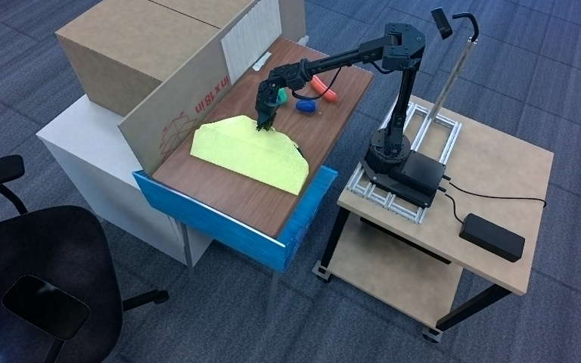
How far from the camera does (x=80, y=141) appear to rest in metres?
1.12

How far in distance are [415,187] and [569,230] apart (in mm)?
1194

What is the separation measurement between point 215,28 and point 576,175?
184.2 cm

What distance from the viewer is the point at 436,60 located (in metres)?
2.29

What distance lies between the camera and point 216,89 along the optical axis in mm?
1076

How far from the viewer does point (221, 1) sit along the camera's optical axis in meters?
1.13

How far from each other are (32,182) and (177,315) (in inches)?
34.96

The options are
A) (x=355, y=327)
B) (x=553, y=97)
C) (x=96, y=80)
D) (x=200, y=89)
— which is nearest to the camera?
(x=200, y=89)

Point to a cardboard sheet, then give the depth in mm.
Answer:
(176, 115), 962 mm

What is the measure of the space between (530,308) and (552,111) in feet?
3.92

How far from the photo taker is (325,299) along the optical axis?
145.3 centimetres

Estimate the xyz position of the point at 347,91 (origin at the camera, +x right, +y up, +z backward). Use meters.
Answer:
(0.172, 0.272, -1.151)

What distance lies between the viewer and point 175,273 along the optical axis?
4.821ft

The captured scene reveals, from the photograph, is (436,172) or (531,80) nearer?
(436,172)

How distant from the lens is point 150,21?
3.466 ft

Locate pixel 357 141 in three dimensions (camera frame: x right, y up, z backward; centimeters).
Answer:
(33.2, 20.1, -189.9)

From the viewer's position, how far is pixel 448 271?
138.9 centimetres

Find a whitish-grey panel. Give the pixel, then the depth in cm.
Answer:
[249, 39], 113.1 cm

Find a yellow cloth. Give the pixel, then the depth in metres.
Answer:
(222, 144), 0.967 metres

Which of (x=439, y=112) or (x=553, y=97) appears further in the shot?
(x=553, y=97)
